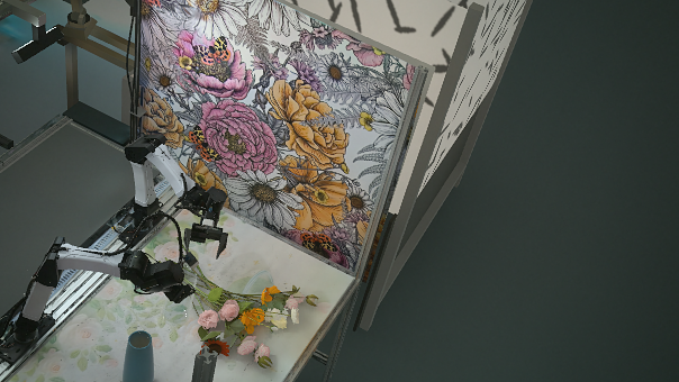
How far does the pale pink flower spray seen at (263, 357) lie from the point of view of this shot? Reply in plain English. The camera is separated from the pale pink flower spray seen at (263, 357) by 9.0 feet.
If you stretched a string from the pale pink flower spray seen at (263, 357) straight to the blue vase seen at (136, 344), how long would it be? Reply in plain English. The direct distance between the pale pink flower spray seen at (263, 357) and the blue vase seen at (136, 344) works out to 1.4 feet.
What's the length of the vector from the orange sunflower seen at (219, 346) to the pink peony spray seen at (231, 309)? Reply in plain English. The distance separating the orange sunflower seen at (219, 346) and the pink peony spray seen at (231, 309) is roughly 0.4 feet.
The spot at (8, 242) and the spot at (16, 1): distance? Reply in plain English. A string stretched from the spot at (8, 242) to the spot at (16, 1) would measure 3.3 feet.
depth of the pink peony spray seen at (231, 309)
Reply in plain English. The pink peony spray seen at (231, 309) is at a depth of 9.2 feet.
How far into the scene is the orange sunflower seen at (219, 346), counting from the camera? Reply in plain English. The distance from the camera to the orange sunflower seen at (219, 346) is 9.1 feet.
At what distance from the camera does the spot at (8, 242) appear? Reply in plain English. The spot at (8, 242) appears at a camera distance of 9.7 feet.
